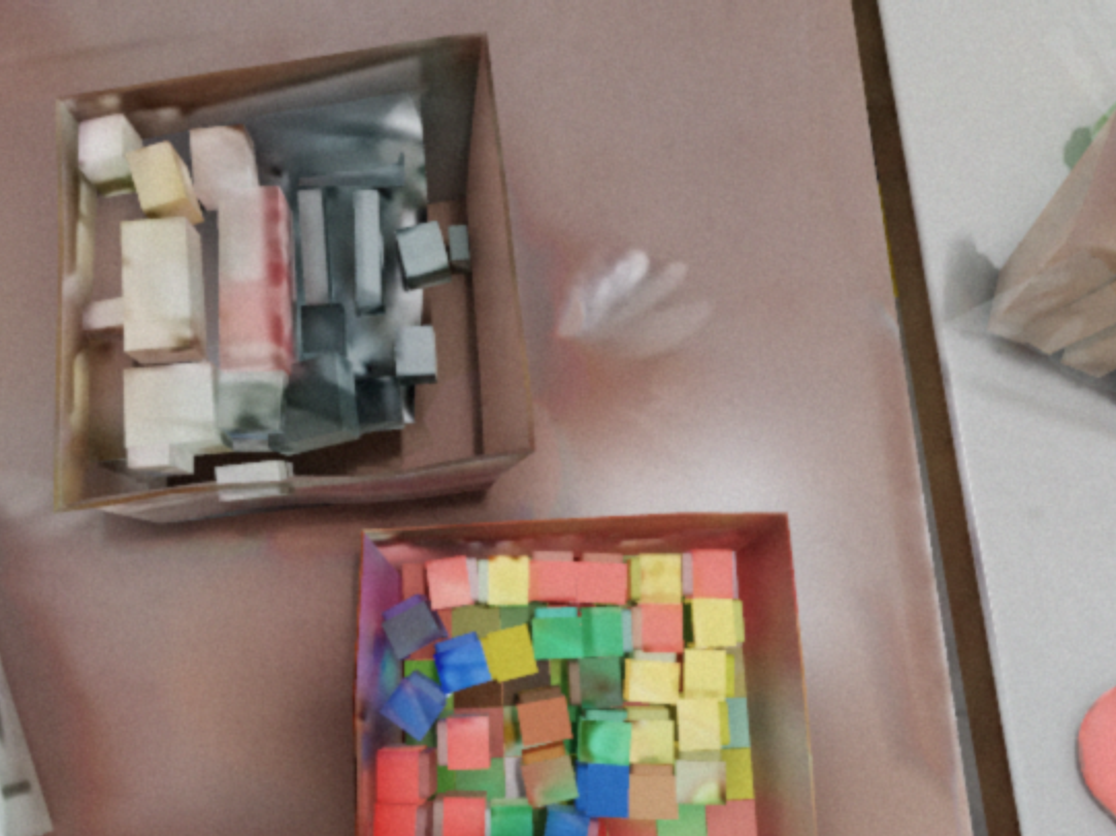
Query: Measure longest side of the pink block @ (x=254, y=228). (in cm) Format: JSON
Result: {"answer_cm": 5.5}
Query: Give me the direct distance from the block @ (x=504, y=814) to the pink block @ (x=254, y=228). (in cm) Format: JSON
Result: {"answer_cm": 18.6}
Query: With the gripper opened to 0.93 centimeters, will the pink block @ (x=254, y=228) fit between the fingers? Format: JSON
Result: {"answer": false}
